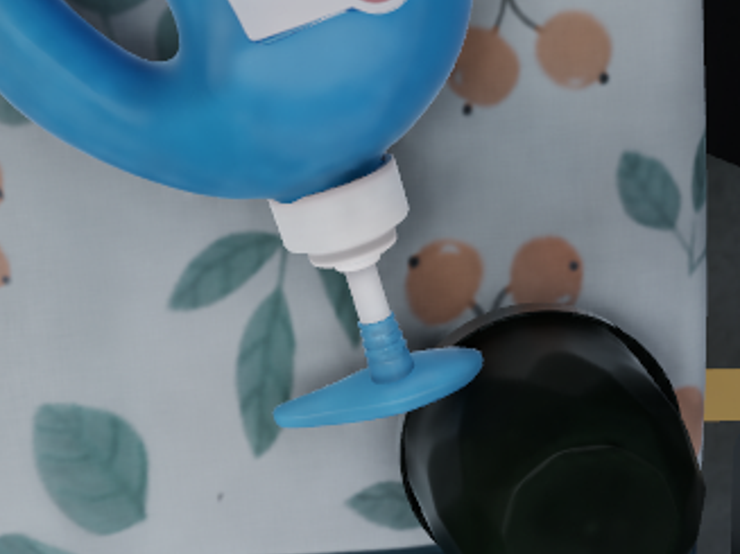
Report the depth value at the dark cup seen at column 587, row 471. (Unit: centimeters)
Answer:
about 36.0 cm
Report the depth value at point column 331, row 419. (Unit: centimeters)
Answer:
about 39.0 cm
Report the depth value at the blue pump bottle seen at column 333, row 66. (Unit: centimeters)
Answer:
about 33.6 cm
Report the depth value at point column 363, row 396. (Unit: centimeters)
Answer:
about 38.7 cm
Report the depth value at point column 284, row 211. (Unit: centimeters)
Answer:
about 36.8 cm
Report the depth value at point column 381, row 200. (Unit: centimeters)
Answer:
about 36.6 cm
